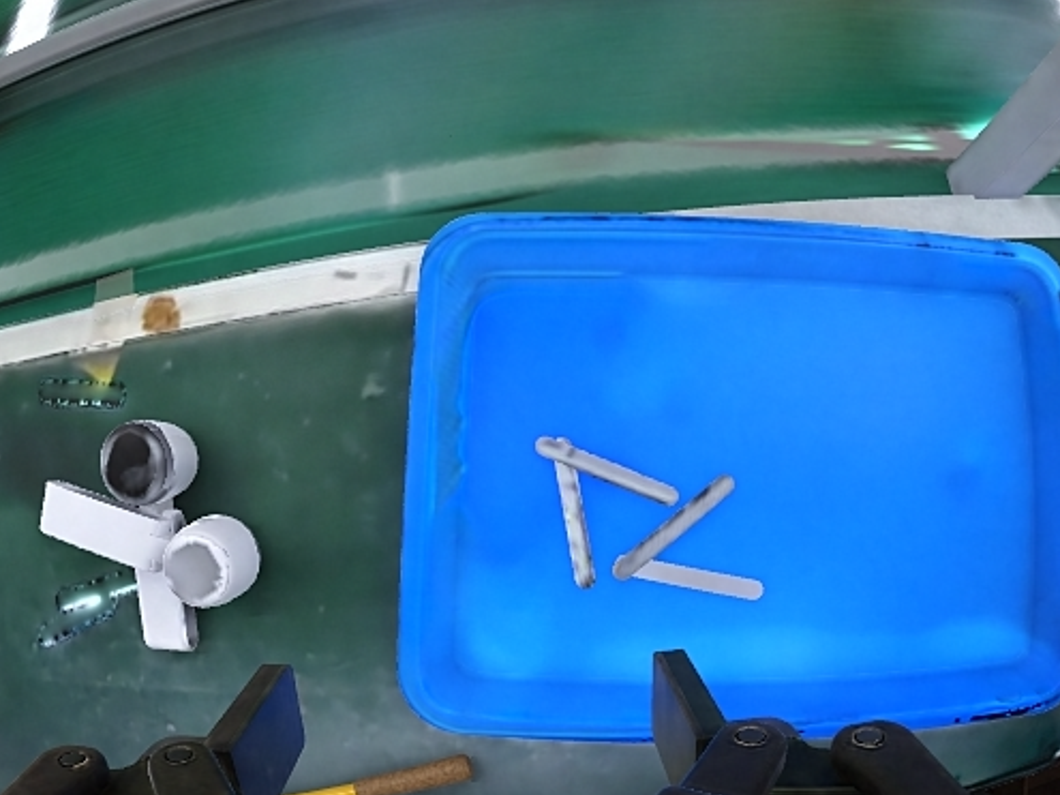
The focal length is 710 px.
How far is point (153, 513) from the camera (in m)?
0.454
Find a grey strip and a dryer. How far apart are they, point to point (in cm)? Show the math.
Grey strip: pixel (705, 500), depth ≈ 44.9 cm
Dryer: pixel (200, 553), depth ≈ 41.9 cm
Offset in the image plane ≈ 32.8 cm
Depth offset = 44.9 − 41.9 = 3.0 cm
Total distance = √(offset in the image plane² + depth offset²) = √(32.8² + 3.0²) = 32.9 cm
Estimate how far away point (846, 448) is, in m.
0.446
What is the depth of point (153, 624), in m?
0.458
